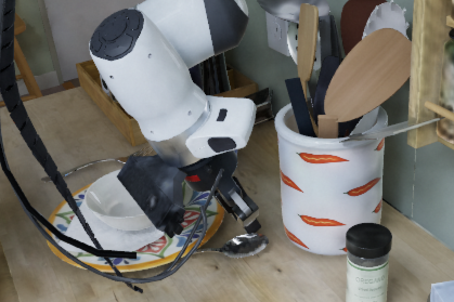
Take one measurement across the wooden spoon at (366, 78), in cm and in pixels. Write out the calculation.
True span ≈ 13.8 cm
Edges: (318, 126), (407, 38)
Span in pixels = sqrt((407 - 318)^2 + (126 - 38)^2) = 125 px
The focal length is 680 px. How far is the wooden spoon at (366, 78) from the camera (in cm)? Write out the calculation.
Distance = focal length * true span / span in pixels = 680 * 13.8 / 125 = 75.1 cm
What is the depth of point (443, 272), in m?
0.85
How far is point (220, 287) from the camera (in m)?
0.88
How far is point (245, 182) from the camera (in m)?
1.09
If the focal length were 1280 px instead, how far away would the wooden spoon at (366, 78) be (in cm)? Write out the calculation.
Distance = focal length * true span / span in pixels = 1280 * 13.8 / 125 = 141.3 cm
